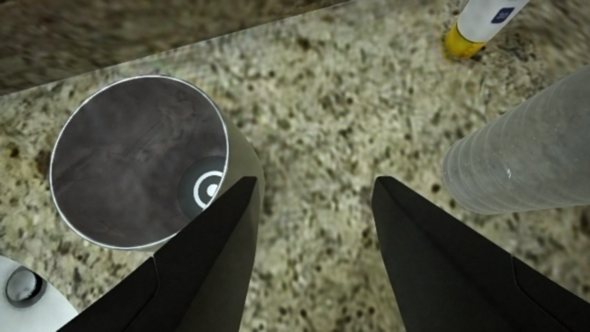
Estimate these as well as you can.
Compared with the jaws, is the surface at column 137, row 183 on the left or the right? The surface at column 137, row 183? left.
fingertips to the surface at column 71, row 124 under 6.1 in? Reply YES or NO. YES
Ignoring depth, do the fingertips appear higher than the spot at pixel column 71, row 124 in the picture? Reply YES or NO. NO.
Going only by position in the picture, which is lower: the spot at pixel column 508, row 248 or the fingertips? The spot at pixel column 508, row 248 is lower in the picture.
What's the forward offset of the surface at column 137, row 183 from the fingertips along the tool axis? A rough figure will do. About 8 cm along the axis.
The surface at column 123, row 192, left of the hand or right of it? Left, that's it.
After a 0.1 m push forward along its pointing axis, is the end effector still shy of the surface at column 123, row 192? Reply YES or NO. NO
